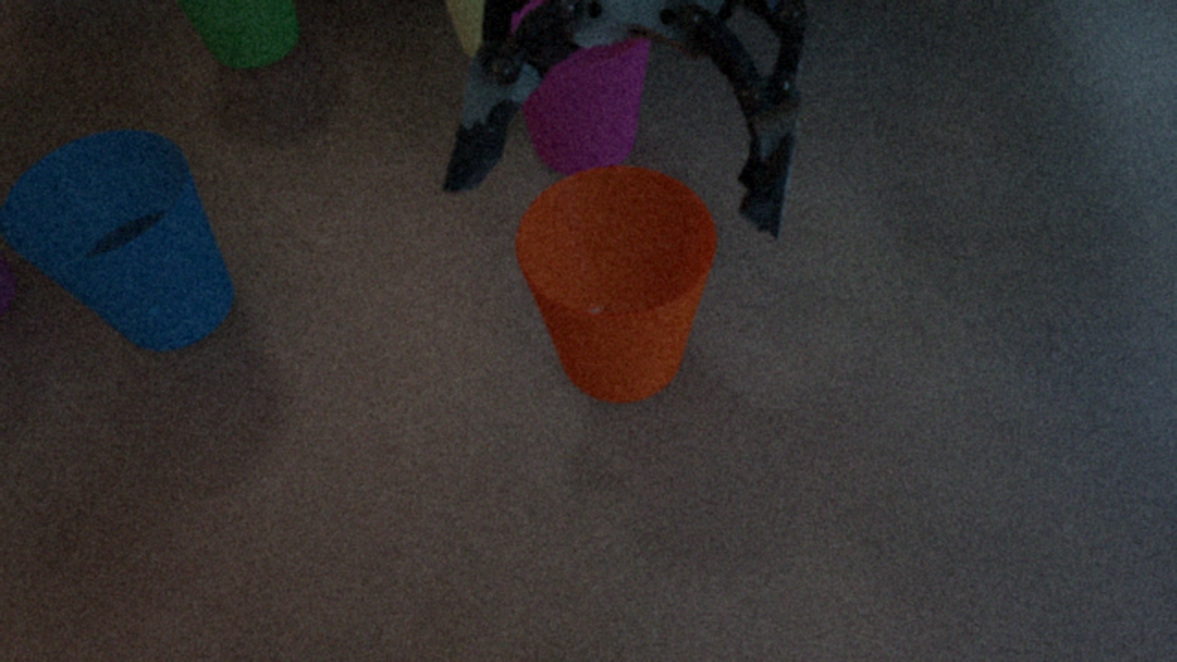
For my lab report, what is the width of the orange-red plastic cup @ (604, 228), in inches?
3.0
I'd like to know the distance between the blue plastic cup @ (131, 210) and the orange-red plastic cup @ (604, 228). Measure in inches.
9.2
What's the camera's distance to the orange-red plastic cup @ (604, 228), in inches?
15.4
